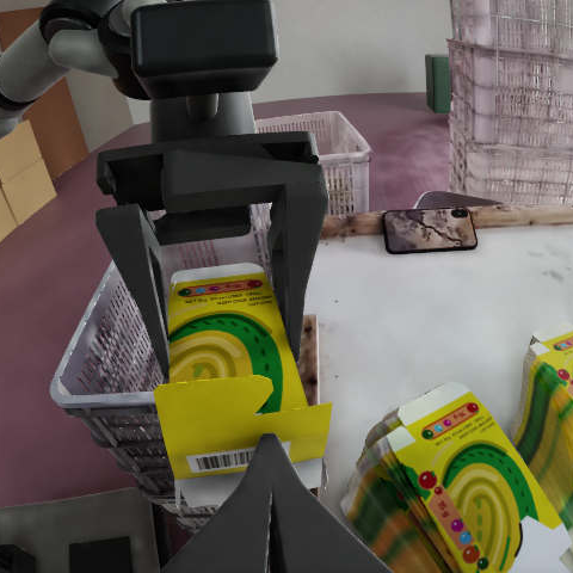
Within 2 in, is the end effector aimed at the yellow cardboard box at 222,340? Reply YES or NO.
YES
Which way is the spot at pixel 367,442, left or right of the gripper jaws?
right
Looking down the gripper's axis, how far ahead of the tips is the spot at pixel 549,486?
about 2.5 in
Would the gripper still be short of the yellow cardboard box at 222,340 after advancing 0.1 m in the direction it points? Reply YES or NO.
NO
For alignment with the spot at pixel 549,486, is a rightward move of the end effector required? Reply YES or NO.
YES
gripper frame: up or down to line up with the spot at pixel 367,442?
down
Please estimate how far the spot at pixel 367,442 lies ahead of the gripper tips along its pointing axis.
about 3.9 in
